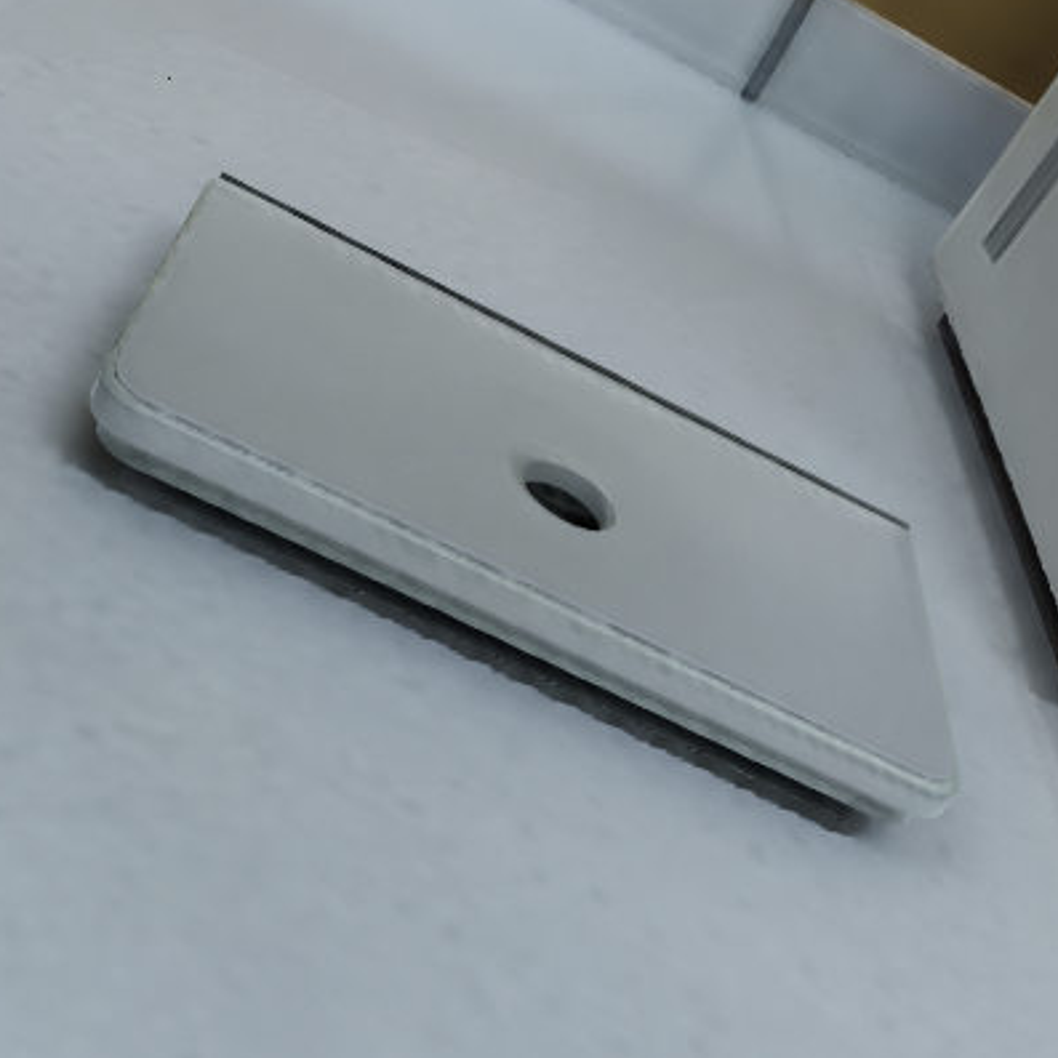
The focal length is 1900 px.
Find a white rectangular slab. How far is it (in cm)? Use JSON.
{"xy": [835, 683], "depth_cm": 37.1}
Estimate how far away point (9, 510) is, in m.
0.326
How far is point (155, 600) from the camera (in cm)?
32.7
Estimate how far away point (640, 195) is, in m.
0.607
